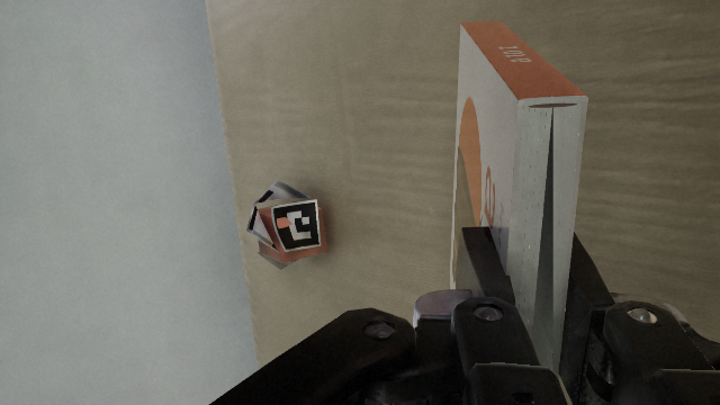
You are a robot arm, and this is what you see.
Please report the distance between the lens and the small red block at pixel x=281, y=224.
Approx. 40.5 cm
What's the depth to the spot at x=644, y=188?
Approx. 24.1 cm
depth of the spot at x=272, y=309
Approx. 50.4 cm
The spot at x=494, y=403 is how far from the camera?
Approx. 9.4 cm
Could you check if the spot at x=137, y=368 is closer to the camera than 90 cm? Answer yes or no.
Yes
